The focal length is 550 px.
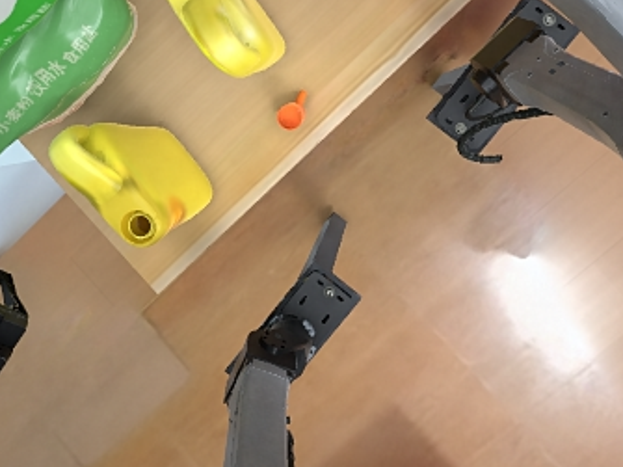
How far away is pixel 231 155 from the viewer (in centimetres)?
76.4

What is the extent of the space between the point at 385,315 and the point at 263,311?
1.102ft

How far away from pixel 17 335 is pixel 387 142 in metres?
1.093

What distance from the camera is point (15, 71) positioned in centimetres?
56.6

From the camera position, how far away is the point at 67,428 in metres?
1.746

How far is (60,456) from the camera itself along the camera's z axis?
177.1 centimetres

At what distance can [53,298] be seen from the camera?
165.4cm

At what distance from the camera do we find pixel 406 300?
4.973 ft

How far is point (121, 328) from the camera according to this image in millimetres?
1647

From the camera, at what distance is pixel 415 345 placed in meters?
1.543

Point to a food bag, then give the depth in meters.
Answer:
(51,64), 0.573 meters

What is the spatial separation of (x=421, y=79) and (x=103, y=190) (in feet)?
3.276

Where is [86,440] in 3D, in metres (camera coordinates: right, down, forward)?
(-0.651, 0.573, 1.746)

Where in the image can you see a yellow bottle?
(136, 177)

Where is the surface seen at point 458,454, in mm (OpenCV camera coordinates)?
(398, 571, 1602)

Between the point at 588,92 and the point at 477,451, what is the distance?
1.358 metres
